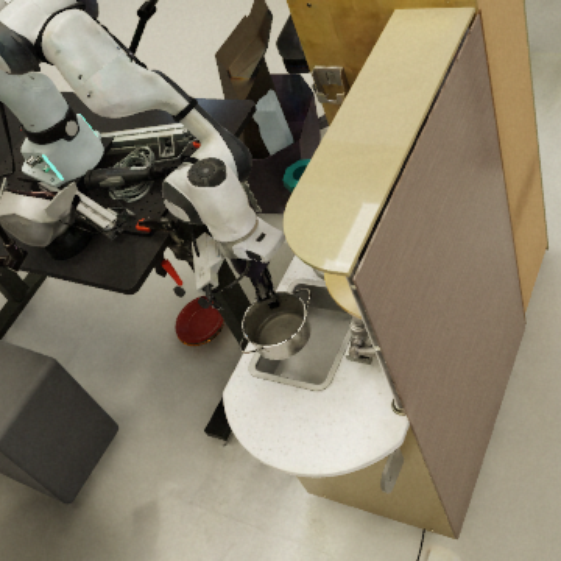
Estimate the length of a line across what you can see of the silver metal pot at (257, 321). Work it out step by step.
Actual size: about 13.5 cm
Opposite edges: (241, 324), (310, 324)
Size in the image = 310 - 241 = 69 px
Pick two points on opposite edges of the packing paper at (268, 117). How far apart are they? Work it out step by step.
Actual size: about 17.4 cm
Opposite edges: (260, 98), (282, 147)
Size in the image = sqrt((282 - 260)^2 + (147 - 98)^2) = 54 px
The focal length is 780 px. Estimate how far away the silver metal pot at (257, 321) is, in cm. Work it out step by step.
Distance = focal length * actual size / size in the image = 780 * 13.5 / 69 = 152.6 cm
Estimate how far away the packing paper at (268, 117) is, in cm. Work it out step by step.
Distance = focal length * actual size / size in the image = 780 * 17.4 / 54 = 251.3 cm
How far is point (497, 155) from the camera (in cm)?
163.4
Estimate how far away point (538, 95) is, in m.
2.663
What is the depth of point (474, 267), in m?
1.604
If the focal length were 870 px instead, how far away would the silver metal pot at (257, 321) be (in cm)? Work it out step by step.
Distance = focal length * actual size / size in the image = 870 * 13.5 / 69 = 170.2 cm
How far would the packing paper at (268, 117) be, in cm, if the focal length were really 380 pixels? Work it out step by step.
Distance = focal length * actual size / size in the image = 380 * 17.4 / 54 = 122.4 cm
